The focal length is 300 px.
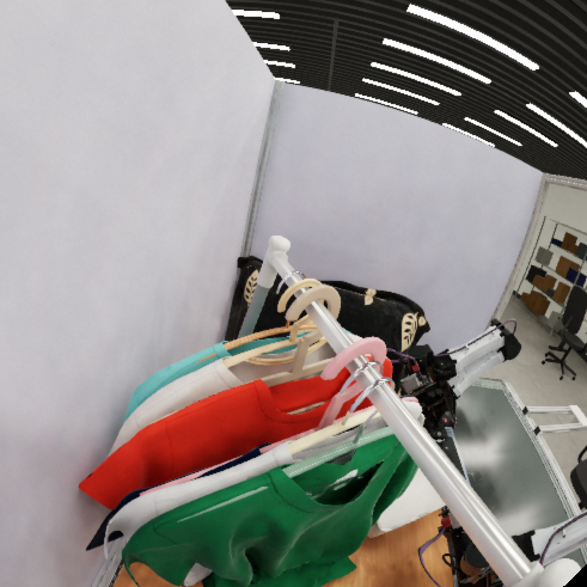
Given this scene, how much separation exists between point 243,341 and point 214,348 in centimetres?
3.7

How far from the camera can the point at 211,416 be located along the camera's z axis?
0.315m

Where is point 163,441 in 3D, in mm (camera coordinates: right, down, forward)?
(-146, 175, 295)

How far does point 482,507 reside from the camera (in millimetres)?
124

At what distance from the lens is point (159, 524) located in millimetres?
185

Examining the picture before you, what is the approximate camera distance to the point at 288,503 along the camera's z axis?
229 mm

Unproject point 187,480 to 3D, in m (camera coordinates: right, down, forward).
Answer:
(-0.091, 0.170, 0.222)

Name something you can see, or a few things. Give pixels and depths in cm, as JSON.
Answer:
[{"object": "light green hanger", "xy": [307, 462], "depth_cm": 23.0}, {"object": "pink hanger", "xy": [353, 352], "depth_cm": 23.6}, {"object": "metal clothes rail", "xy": [444, 482], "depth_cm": 14.7}]

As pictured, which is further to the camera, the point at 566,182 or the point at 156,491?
the point at 566,182

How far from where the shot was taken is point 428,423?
87.6cm

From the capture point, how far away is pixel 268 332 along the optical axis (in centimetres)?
38.8

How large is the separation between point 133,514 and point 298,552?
36.5 cm

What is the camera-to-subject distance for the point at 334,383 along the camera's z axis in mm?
445

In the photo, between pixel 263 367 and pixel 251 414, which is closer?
pixel 251 414

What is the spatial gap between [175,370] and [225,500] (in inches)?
7.18

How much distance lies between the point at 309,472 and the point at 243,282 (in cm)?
79.4

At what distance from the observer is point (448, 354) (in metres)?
0.799

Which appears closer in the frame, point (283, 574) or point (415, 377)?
point (283, 574)
